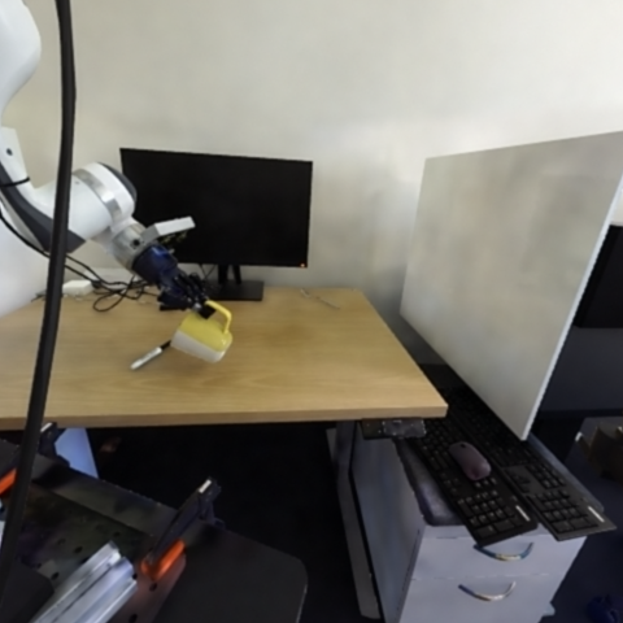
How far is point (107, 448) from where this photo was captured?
137.2 centimetres

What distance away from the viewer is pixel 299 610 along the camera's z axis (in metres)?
0.327

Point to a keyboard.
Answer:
(465, 408)

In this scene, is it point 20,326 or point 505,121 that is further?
point 505,121

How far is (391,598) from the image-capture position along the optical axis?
874 mm

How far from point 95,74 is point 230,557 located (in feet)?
4.607

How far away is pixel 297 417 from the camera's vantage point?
24.25 inches

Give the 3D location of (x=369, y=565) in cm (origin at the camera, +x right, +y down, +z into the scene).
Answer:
(19.0, 83.7, 106.1)

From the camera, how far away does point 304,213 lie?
1.047 metres

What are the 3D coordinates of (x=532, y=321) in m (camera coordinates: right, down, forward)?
(0.488, 0.017, 0.680)

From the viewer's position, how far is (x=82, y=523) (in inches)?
14.70

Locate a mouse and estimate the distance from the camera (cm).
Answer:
(466, 460), 71.5 cm

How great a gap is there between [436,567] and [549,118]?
1593 mm

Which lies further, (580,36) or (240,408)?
(580,36)

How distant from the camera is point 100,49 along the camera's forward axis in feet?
3.118

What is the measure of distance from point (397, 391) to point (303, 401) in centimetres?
21.3

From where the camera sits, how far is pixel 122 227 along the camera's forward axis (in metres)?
0.567

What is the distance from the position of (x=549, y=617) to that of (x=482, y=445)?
25.89 inches

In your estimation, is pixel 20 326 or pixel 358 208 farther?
pixel 358 208
